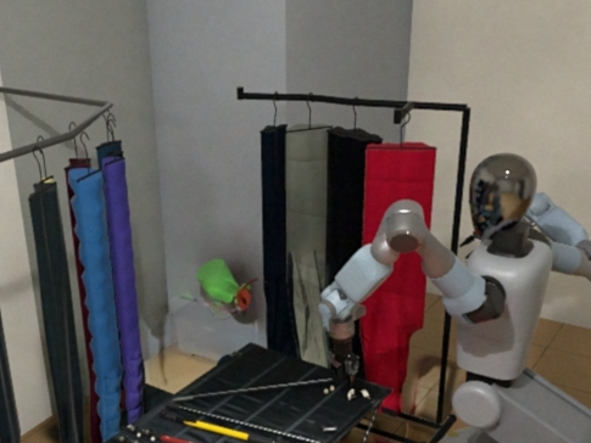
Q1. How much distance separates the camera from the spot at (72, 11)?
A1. Looks like 3.05 m.

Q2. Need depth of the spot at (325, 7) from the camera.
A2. The spot at (325, 7) sits about 3.33 m away.

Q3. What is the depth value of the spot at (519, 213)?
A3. I'd estimate 2.33 m.

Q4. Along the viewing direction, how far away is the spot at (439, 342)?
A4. Maybe 3.97 m.

